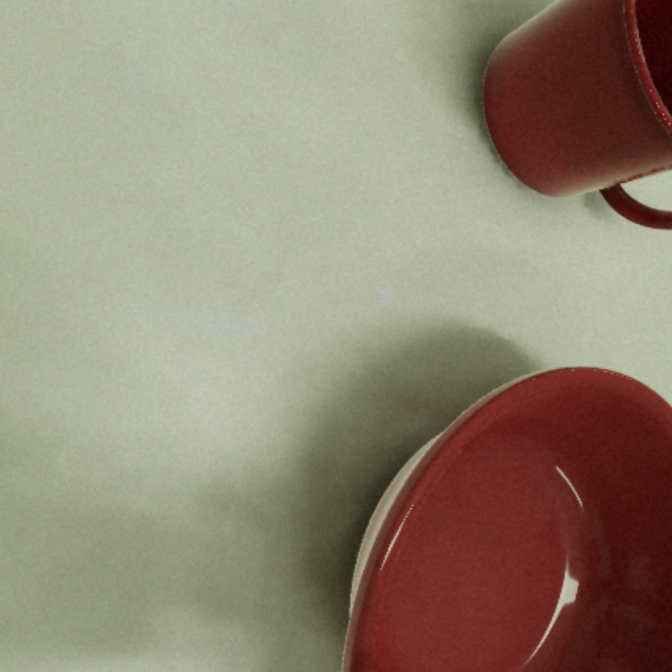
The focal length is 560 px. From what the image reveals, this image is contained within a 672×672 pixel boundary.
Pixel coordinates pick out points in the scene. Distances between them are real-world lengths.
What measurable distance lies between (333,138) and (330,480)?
124 millimetres

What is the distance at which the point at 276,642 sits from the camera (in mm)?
198

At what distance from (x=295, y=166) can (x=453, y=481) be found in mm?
133

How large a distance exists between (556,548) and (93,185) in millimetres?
225

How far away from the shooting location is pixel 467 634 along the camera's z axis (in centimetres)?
22.1

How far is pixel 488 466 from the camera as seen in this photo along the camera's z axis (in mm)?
224

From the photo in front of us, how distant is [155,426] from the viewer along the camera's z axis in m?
0.182

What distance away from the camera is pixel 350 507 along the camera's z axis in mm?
208

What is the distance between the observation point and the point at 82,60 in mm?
171

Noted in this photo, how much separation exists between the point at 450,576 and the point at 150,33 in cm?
21.7

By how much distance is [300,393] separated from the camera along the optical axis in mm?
200

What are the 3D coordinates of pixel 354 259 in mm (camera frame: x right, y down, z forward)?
(8, -29, 207)

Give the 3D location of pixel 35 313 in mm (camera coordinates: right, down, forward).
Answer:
(-82, -8, 169)

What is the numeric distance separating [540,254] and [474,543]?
126mm

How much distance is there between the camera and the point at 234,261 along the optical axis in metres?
0.190

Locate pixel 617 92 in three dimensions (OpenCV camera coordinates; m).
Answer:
(0.095, -0.081, 0.168)

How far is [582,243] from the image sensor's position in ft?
0.832

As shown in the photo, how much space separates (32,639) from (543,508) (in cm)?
18.2
